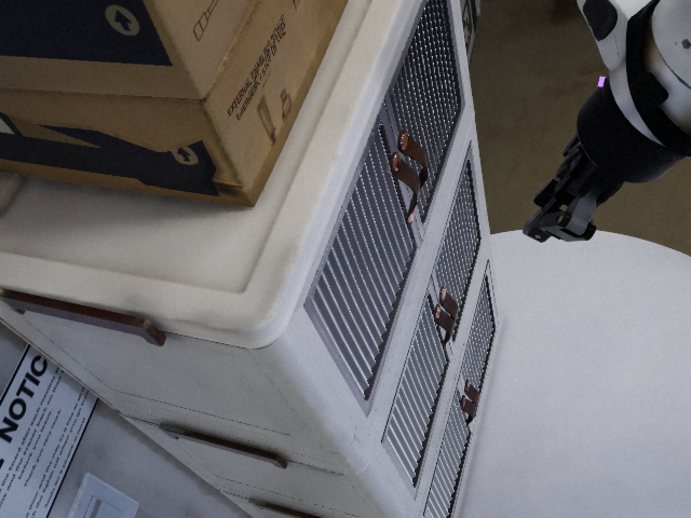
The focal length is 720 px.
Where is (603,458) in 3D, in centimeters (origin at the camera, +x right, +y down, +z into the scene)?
(40.6, 31.4, 114.3)

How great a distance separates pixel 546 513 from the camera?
1.12 meters

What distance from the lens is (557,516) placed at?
1.11 meters

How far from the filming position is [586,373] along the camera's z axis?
122.5 cm

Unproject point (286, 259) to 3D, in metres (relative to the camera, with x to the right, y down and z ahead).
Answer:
(-0.038, 0.000, 0.465)

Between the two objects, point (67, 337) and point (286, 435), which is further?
point (286, 435)

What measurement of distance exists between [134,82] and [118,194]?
0.481ft

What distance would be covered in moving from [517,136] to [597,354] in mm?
1407

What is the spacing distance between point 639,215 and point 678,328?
1.07 m

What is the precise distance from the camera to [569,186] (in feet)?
1.77

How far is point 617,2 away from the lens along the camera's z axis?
17.61 inches

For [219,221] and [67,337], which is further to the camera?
[67,337]

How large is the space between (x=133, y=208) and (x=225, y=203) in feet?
0.25

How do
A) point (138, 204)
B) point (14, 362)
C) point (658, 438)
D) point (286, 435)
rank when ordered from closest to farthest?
1. point (138, 204)
2. point (286, 435)
3. point (14, 362)
4. point (658, 438)

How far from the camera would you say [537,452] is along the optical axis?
1.17m

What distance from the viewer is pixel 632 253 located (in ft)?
4.37

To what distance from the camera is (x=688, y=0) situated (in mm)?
396

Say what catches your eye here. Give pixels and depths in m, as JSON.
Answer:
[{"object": "cabinet tier", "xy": [425, 343], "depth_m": 0.846}]
